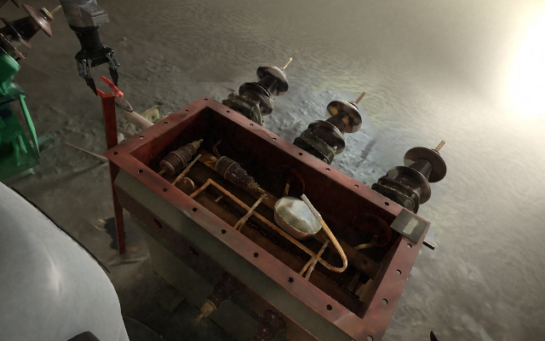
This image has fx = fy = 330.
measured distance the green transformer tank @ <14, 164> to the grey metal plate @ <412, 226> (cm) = 147.3
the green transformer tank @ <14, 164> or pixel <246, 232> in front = pixel <246, 232>
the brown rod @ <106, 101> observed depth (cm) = 68.1
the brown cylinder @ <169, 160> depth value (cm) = 85.0
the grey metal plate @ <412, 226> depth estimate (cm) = 75.1
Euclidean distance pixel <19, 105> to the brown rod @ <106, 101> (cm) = 134.7
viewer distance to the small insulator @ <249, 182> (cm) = 84.7
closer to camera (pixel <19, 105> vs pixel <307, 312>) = pixel <307, 312>
